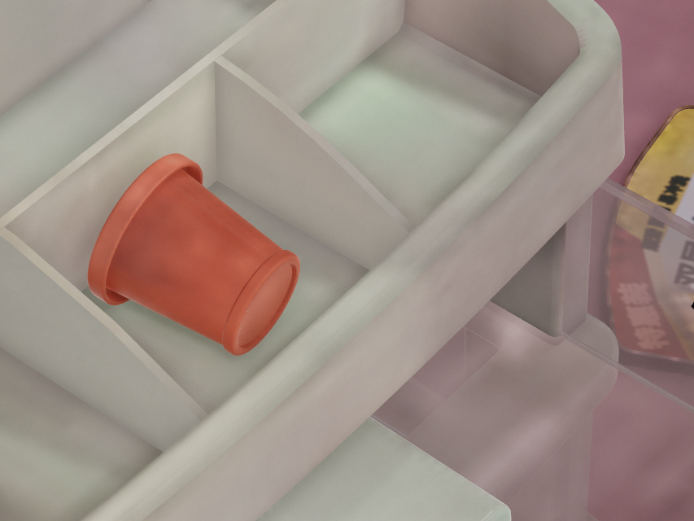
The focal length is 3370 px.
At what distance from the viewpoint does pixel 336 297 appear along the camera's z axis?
0.62 m

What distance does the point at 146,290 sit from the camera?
1.973ft

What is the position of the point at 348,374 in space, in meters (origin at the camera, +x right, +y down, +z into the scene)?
(0.000, 0.020, 0.595)

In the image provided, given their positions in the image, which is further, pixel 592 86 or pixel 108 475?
pixel 592 86

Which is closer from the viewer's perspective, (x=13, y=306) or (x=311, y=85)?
(x=13, y=306)

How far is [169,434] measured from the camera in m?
0.59

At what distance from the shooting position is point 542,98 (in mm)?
629

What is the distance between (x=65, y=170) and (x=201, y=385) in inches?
1.79

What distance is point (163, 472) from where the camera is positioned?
0.57m

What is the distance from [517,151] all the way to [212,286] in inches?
2.54

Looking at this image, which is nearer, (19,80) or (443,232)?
(443,232)

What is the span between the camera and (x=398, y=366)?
609mm

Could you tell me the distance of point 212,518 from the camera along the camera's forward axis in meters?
0.58

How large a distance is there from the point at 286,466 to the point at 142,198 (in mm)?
54

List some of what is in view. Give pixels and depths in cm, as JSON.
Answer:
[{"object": "small red container", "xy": [185, 278], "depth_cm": 59.7}]

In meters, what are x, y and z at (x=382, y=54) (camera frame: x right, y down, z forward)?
(0.007, -0.041, 0.665)

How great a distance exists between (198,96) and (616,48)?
0.265 ft

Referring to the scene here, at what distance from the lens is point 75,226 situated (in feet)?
1.99
